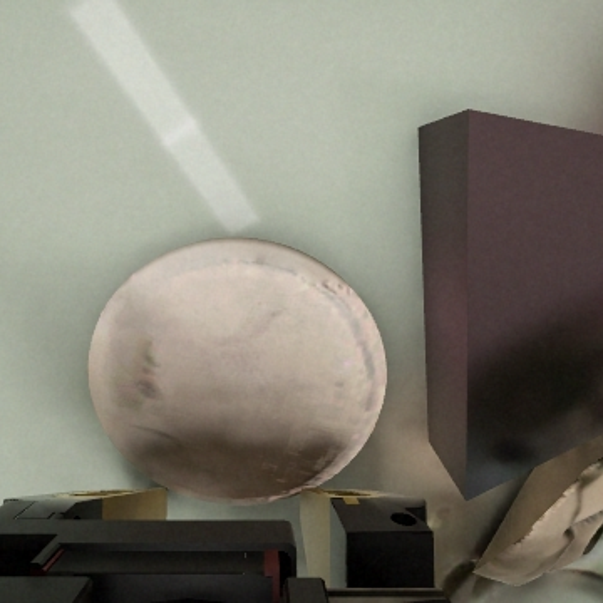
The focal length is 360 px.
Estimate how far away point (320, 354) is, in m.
0.13
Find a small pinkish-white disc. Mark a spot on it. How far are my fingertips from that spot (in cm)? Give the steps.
Where the fingertips would meet: at (233, 504), depth ≈ 15.3 cm
Small pinkish-white disc: at (196, 354), depth ≈ 12.8 cm
Forward = object depth - fingertip depth = 12.8 - 15.3 = -2.5 cm
Right of the fingertips ≈ -1.1 cm
Down from the fingertips ≈ -6.7 cm
Straight-line distance = sqrt(forward^2 + right^2 + down^2) = sqrt((-2.5)^2 + (-1.1)^2 + (-6.7)^2) = 7.2 cm
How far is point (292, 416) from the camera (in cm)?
13.6
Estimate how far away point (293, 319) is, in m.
0.12
